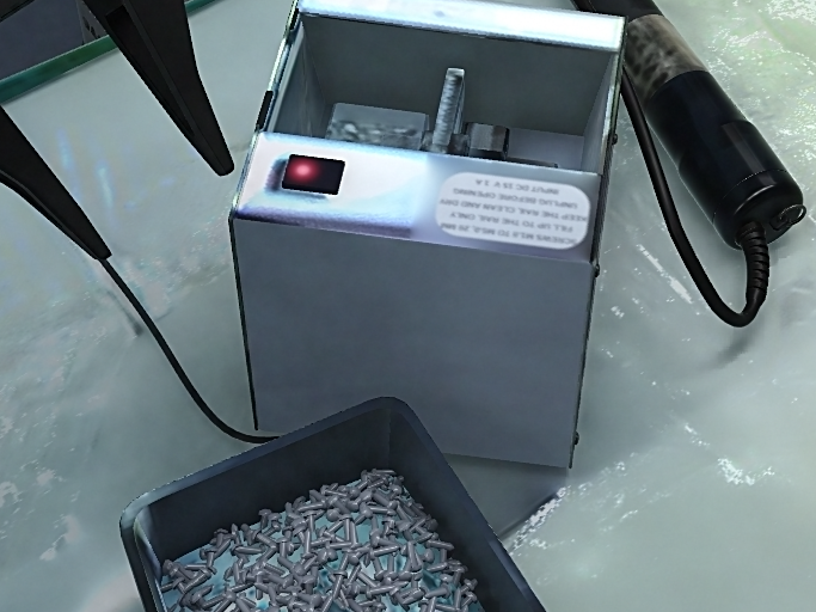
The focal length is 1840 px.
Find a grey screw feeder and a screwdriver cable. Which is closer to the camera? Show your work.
Grey screw feeder: pixel (384, 184), depth: about 63.7 cm
Screwdriver cable: pixel (754, 237), depth: about 79.1 cm
Compare the depths: 63.7 < 79.1
Answer: grey screw feeder
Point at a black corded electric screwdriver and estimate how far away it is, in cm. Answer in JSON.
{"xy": [688, 109], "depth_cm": 81.8}
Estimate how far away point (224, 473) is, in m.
0.651
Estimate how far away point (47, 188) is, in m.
0.517
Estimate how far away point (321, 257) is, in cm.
63.3
